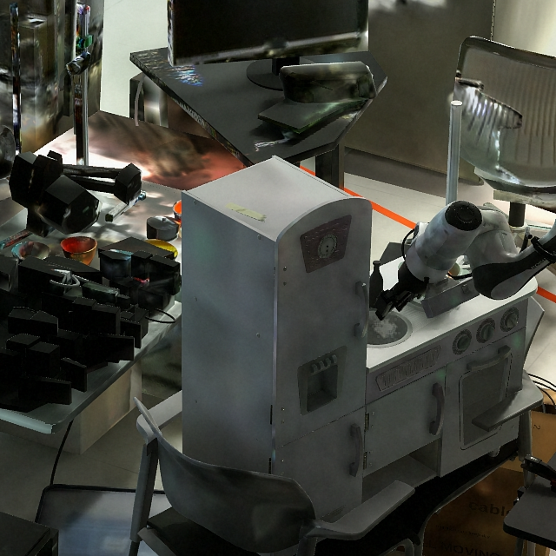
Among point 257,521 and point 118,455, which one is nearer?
point 257,521

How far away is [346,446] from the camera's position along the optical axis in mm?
4646

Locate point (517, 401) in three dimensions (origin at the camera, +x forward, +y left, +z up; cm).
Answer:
(494.0, -53.4, -27.6)

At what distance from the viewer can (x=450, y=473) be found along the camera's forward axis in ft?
16.48

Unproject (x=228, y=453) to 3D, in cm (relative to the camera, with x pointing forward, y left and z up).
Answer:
(462.7, 10.4, -36.8)

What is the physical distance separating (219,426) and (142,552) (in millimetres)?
753

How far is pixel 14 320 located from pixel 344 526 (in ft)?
3.43

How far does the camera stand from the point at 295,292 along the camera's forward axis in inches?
171.21

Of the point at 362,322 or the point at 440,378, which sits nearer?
the point at 362,322

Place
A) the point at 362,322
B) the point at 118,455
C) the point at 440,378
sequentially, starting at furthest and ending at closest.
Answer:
the point at 118,455 → the point at 440,378 → the point at 362,322

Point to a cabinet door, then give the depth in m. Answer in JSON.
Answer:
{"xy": [323, 234], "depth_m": 4.335}

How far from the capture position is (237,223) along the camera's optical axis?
434.1 cm

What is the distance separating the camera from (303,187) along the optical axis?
4.48 metres

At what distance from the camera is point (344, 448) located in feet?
15.24

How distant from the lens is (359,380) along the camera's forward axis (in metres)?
4.59

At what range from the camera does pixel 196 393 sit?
464.3cm

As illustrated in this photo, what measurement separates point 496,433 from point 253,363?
0.80m

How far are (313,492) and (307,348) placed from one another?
0.36m
